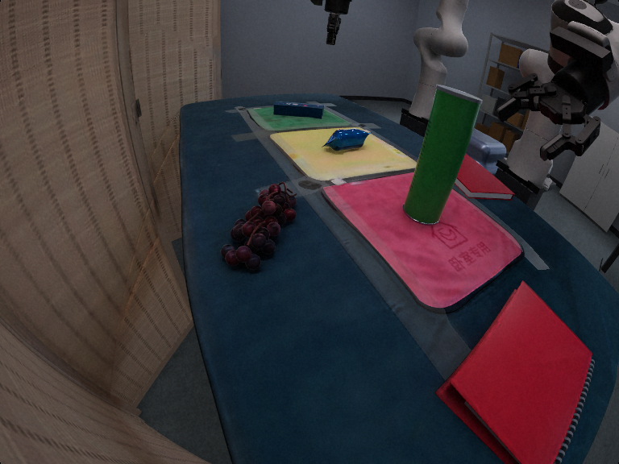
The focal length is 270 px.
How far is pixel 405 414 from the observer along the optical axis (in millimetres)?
186

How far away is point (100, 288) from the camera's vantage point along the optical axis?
1.636 ft

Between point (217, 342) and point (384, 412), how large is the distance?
16.9 cm

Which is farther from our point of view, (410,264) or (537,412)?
(410,264)

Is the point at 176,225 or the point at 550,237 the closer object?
the point at 550,237

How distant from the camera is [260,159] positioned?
538 millimetres

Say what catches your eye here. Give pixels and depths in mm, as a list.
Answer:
- pink towel (461, 238): 374 mm
- red spiral notebook (512, 412): 158 mm
- green chips can (433, 167): 338 mm
- dark blue toothpaste box (280, 108): 784 mm
- yellow towel (306, 138): 642 mm
- red hardback notebook (475, 180): 517 mm

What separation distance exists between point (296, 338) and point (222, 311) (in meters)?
0.082

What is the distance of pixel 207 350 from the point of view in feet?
0.736

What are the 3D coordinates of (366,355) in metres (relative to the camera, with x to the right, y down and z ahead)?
(0.055, 0.119, 0.234)

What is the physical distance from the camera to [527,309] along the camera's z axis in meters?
0.251

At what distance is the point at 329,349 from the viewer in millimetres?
238

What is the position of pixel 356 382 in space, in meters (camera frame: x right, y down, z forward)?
(0.043, 0.136, 0.212)

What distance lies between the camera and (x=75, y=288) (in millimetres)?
424

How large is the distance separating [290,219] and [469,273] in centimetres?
26.1

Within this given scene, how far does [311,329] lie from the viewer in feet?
0.832

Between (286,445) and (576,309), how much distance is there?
0.468 metres

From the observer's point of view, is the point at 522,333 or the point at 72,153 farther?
the point at 72,153
